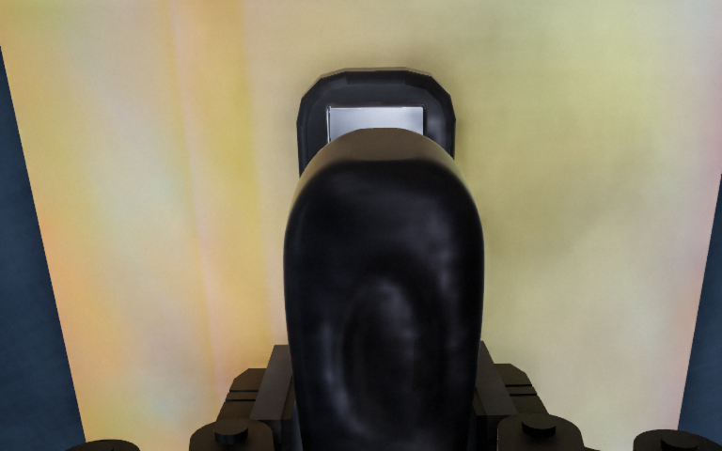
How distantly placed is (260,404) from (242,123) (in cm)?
6.0

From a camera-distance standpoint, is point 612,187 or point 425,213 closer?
point 425,213

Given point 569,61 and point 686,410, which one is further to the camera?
point 686,410

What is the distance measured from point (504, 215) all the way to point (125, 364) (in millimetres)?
95

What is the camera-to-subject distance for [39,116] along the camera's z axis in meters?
0.155

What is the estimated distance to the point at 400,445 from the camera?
0.114 m

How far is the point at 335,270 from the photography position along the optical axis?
0.330 feet

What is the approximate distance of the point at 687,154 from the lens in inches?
6.21

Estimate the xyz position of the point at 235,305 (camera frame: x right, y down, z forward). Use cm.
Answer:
(-2.9, 1.8, 17.2)

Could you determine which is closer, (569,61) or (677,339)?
(569,61)

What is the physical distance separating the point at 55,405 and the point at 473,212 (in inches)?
5.47

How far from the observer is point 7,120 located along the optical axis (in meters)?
0.162

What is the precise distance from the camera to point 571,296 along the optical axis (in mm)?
171

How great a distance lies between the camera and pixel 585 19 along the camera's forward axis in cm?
14.7

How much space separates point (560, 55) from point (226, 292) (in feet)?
0.289

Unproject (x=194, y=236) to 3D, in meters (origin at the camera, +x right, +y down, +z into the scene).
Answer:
(-0.037, 0.002, 0.165)

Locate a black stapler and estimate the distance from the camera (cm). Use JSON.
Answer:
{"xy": [410, 381], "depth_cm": 11.0}

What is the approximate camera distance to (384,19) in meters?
0.147
